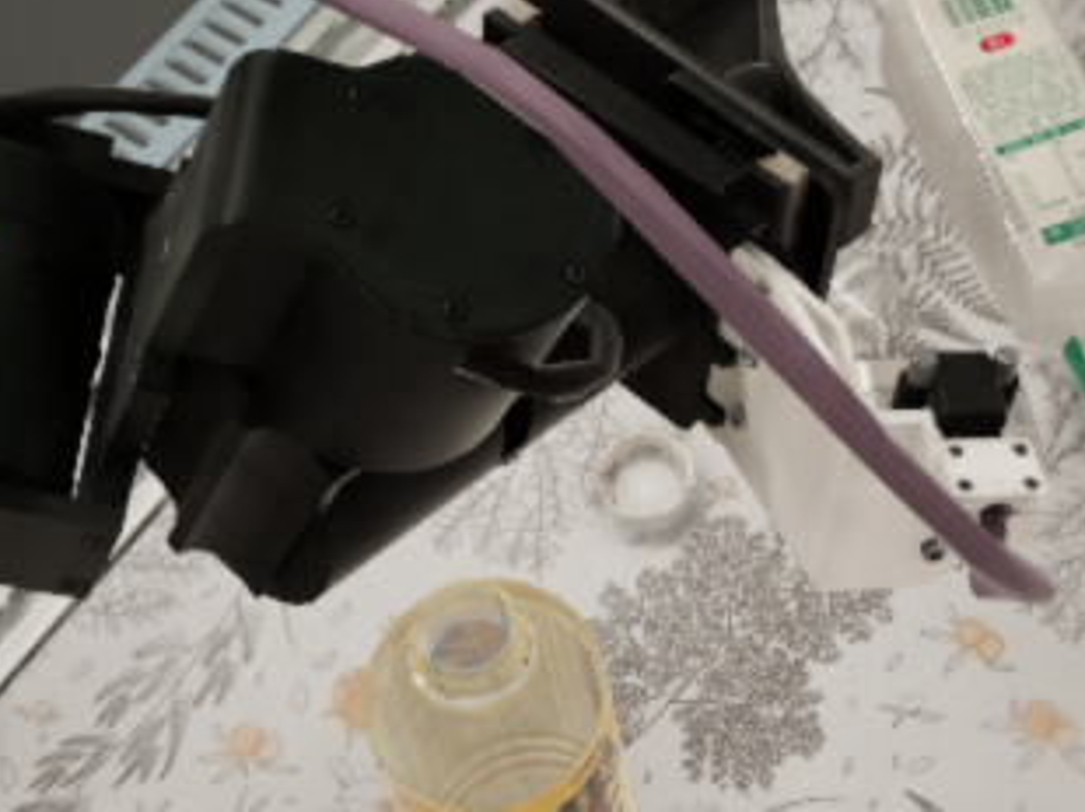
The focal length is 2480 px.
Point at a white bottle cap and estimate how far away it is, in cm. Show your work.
Pixel: (645, 481)
Opposite edges: (645, 431), (645, 531)
Size in the image = 531 - 431 = 100 px
Real size ≈ 3.6 cm
Depth = focal length · real size / size in the image = 2480 · 3.6 / 100 = 89.3 cm
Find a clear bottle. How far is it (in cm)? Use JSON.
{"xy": [1065, 180], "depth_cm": 86.1}
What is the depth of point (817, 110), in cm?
54.4
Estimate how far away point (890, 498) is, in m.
0.522
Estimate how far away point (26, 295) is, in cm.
46.6
